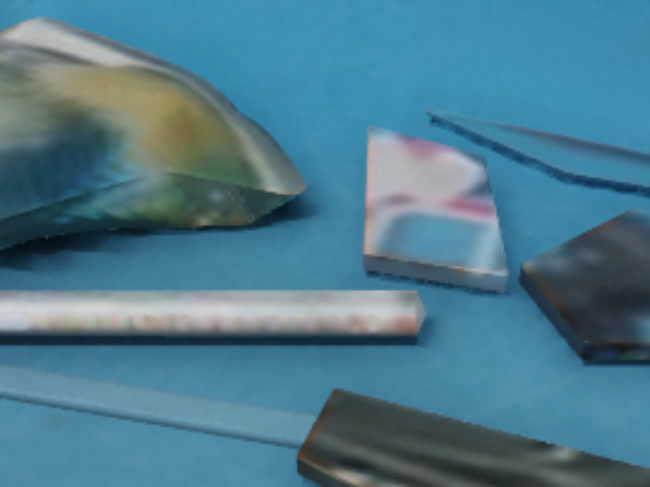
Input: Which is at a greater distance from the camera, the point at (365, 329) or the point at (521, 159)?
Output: The point at (521, 159).
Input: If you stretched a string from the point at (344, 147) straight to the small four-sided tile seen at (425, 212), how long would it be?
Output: 2.1 cm.
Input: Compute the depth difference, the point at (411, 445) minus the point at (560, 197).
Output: -3.2 cm.
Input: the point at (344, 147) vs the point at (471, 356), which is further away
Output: The point at (344, 147).
